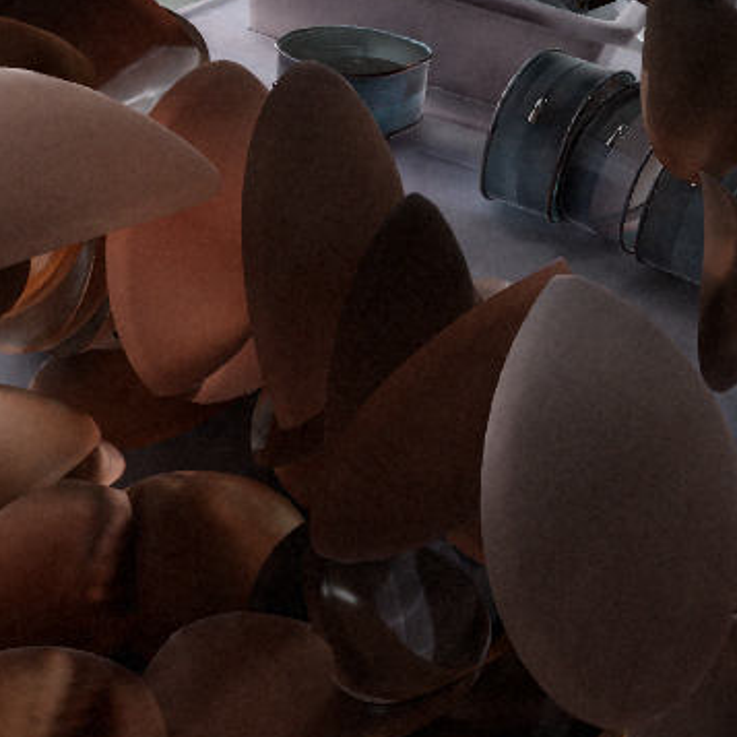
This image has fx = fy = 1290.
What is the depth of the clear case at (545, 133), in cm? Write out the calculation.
Physical size ~ 12.4 cm
Endpoints: (509, 204), (583, 60)
Size in pixels = sqrt((583 - 509)**2 + (204 - 60)**2) = 162 px
Depth = focal length * physical size / size in pixels = 1290 * 12.4 / 162 = 98.7 cm
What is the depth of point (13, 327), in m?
0.560
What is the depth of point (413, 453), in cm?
28.7
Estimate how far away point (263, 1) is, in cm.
124.1
